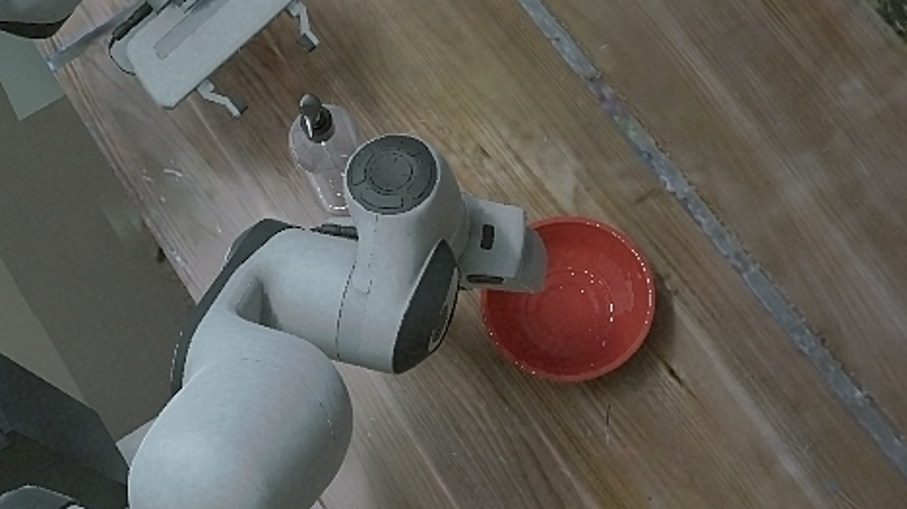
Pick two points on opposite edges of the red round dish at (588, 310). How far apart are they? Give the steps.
Real span: about 16.3 cm
Opposite edges: (522, 369), (621, 233)
Apparent span = sqrt((621 - 522)^2 + (369 - 233)^2) = 168 px
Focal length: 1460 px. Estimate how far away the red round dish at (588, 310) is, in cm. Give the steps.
Distance = focal length * real span / apparent span = 1460 * 16.3 / 168 = 141.7 cm
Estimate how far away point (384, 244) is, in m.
1.096
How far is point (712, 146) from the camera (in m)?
1.463
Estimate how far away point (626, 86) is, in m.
1.496
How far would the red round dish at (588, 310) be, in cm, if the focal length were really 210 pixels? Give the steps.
Distance = focal length * real span / apparent span = 210 * 16.3 / 168 = 20.4 cm
